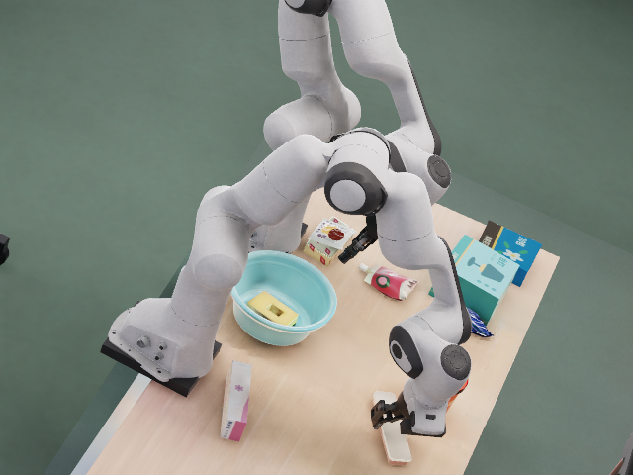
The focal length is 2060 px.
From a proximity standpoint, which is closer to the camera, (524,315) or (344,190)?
(344,190)

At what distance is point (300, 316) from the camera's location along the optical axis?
4.525m

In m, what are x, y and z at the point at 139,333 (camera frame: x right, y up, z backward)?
(-0.362, -0.198, -4.227)

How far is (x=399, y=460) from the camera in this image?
4.250 m

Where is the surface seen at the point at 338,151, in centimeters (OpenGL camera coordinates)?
(4.2, 16.3, -392.6)

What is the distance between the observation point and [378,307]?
463.5 cm

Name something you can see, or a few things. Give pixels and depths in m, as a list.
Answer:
- red pouch [406,285]: 4.684 m

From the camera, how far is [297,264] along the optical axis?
178.28 inches

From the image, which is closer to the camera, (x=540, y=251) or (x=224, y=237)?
(x=224, y=237)

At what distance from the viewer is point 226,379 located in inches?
168.78

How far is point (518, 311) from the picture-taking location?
4.778 meters

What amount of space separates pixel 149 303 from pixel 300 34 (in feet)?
2.140

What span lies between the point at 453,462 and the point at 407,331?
399 millimetres

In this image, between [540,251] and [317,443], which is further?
[540,251]

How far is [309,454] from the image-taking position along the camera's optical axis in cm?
421.6

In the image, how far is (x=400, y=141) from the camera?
169.30 inches

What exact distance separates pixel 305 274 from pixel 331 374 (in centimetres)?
24.5

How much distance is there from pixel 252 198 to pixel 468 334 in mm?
534
